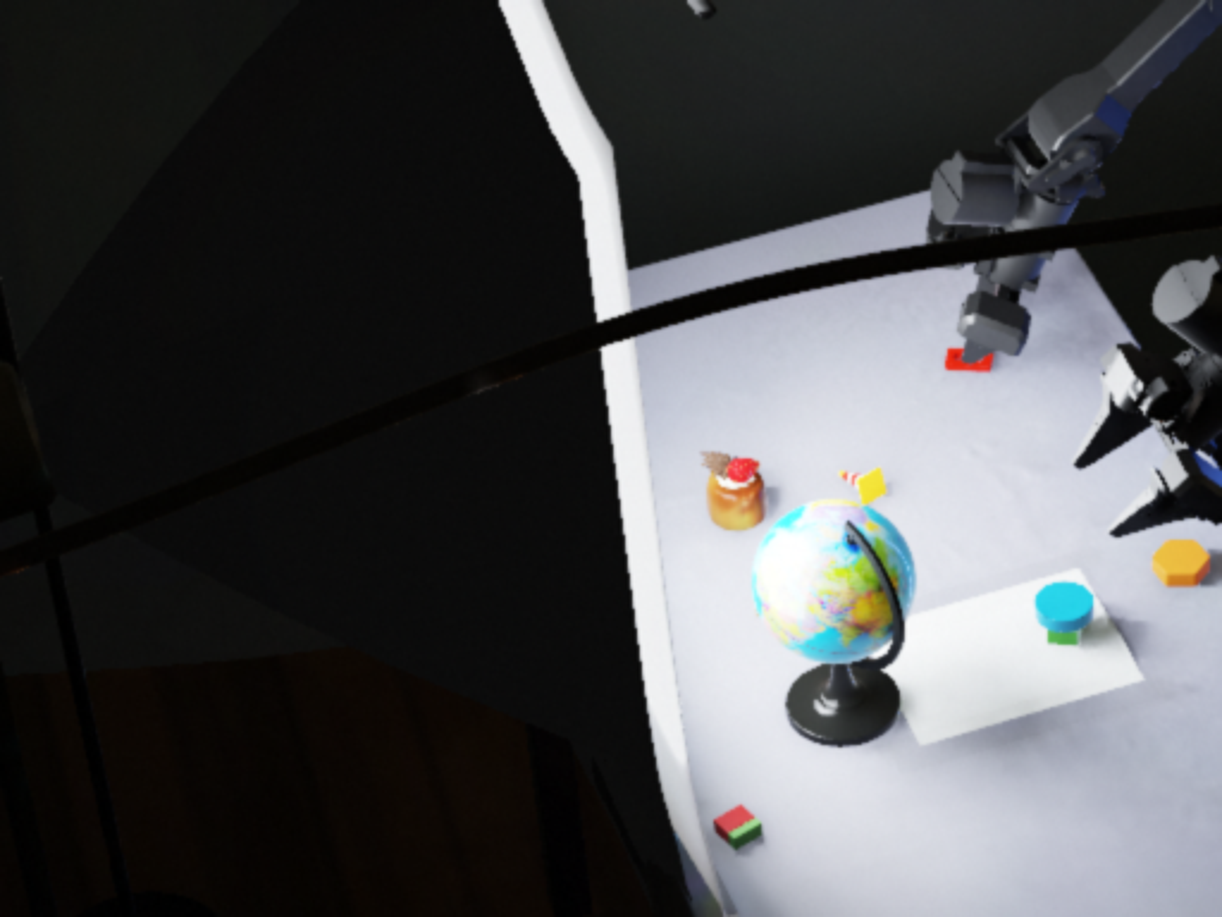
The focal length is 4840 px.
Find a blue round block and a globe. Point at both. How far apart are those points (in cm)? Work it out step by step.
Blue round block: at (1056, 600), depth: about 419.1 cm
Globe: at (838, 579), depth: about 400.8 cm
Offset across the image: about 19.8 cm
Depth offset = 419.1 - 400.8 = 18.3 cm
Distance = sqrt(offset across the image^2 + depth offset^2) = sqrt(19.8^2 + 18.3^2) = 27.0 cm
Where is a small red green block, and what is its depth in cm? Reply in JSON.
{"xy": [729, 827], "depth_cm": 405.3}
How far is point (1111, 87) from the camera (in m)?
4.286
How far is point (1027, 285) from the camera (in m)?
4.402
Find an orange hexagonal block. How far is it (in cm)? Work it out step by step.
Position in the image: (1187, 562)
Opposite edges: (1153, 563), (1210, 563)
Apparent span = 1210 - 1153 = 57 px
Real span: about 4.9 cm
Depth = focal length * real span / apparent span = 4840 * 4.9 / 57 = 416.1 cm
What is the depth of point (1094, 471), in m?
4.377
